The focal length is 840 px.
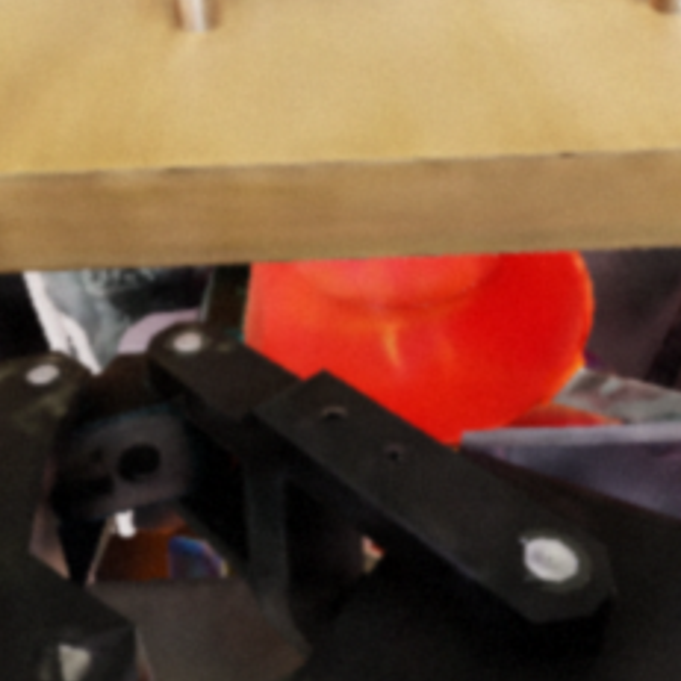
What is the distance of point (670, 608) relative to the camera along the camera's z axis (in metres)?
0.080

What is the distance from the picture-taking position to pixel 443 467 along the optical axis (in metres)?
0.087

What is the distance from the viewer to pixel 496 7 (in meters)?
0.163

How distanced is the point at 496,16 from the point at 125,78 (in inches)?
2.89

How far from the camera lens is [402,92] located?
138 mm

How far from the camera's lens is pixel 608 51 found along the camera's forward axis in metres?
0.149

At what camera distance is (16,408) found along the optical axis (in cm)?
10.3

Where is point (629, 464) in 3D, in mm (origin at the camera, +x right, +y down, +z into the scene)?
(36, 15, 109)

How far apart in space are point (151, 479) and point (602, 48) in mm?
108

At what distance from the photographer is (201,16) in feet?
0.505

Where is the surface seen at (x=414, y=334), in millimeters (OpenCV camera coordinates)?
(23, -3, 262)

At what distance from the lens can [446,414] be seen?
246 mm

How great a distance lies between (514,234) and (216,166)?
1.92 inches

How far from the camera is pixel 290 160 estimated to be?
4.88 inches

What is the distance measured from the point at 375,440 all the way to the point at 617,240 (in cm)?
6.8

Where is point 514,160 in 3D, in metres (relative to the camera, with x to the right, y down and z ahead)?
(0.026, -0.027, 0.125)
